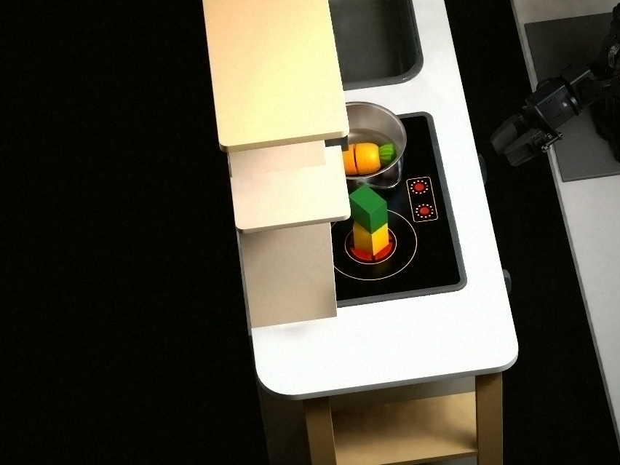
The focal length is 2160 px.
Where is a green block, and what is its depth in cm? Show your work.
Position in the image: (361, 201)
Opposite edges: (350, 194), (385, 223)
Size in pixels = sqrt((385 - 350)^2 + (223 - 194)^2) = 45 px
Physical size: about 5.5 cm
Depth = focal length * physical size / size in pixels = 2160 * 5.5 / 45 = 264.0 cm
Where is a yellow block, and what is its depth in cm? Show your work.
Position in the image: (364, 243)
Opposite edges: (353, 237), (388, 240)
Size in pixels = sqrt((388 - 353)^2 + (240 - 237)^2) = 35 px
Physical size: about 4.2 cm
Depth = focal length * physical size / size in pixels = 2160 * 4.2 / 35 = 259.2 cm
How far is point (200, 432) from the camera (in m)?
3.03
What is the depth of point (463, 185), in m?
2.58
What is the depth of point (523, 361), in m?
3.09
